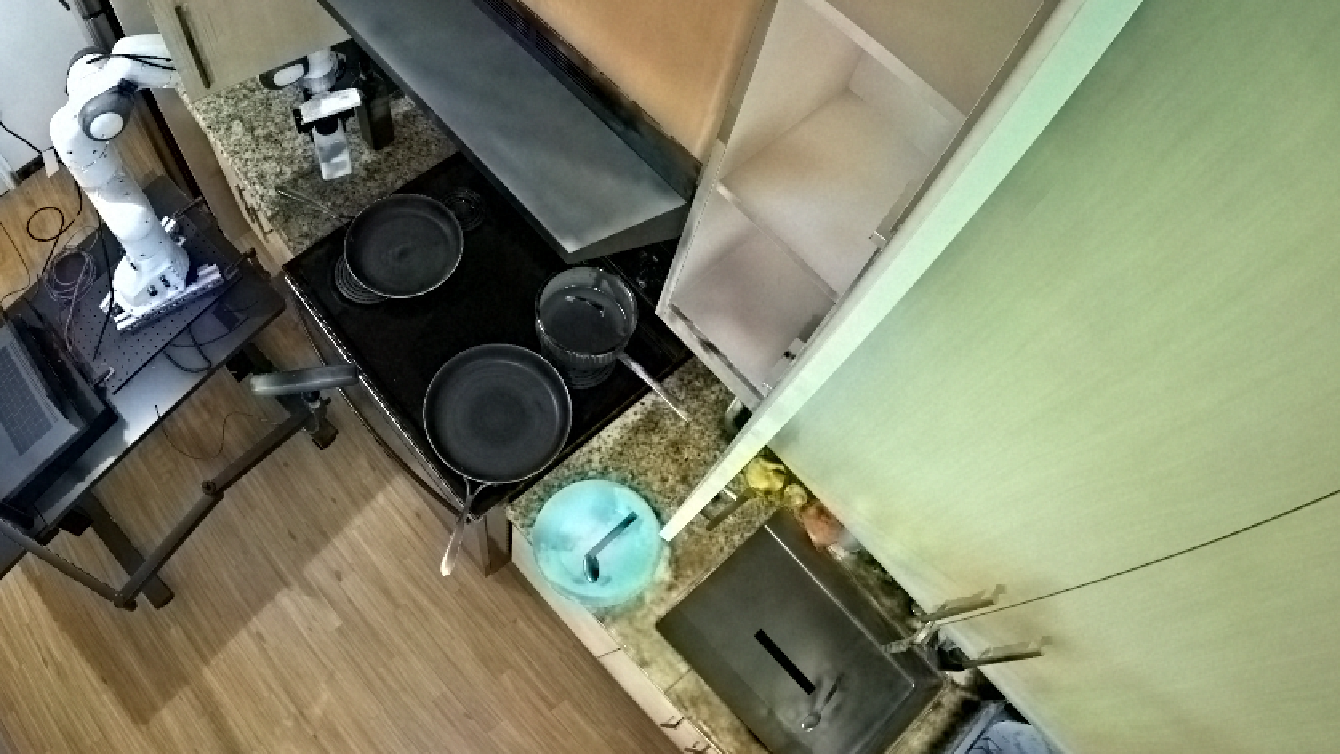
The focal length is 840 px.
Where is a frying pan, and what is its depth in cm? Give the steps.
Location: (529, 417)
Endpoints: (424, 403), (510, 481)
Apparent span = sqrt((510 - 424)^2 + (481 - 403)^2) = 116 px
Physical span ≈ 24.5 cm
Depth = focal length * physical span / apparent span = 840 * 24.5 / 116 = 177.4 cm
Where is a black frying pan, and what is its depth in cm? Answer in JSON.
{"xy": [409, 258], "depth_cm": 193.5}
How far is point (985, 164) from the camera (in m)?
0.368
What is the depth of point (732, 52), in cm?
82.1
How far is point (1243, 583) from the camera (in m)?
0.593
